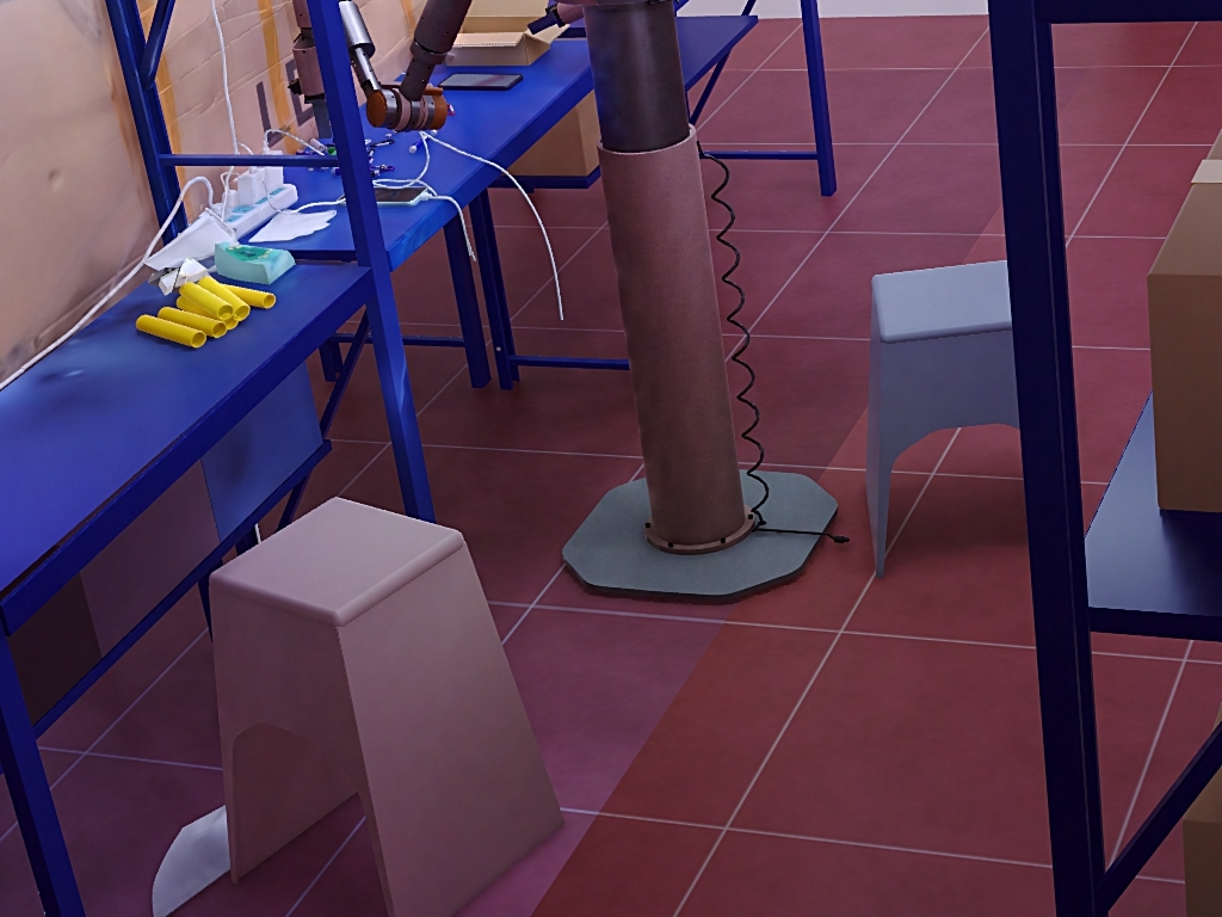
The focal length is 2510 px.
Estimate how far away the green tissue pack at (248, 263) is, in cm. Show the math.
Physical size ≈ 12.5 cm
Edge pixels: (215, 258), (288, 269)
Size in pixels = √((288 - 215)² + (269 - 258)²) = 74 px
Depth = focal length × physical size / size in pixels = 2510 × 12.5 / 74 = 424.0 cm
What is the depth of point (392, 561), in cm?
370.3
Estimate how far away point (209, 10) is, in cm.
434.5
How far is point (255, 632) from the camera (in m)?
3.722
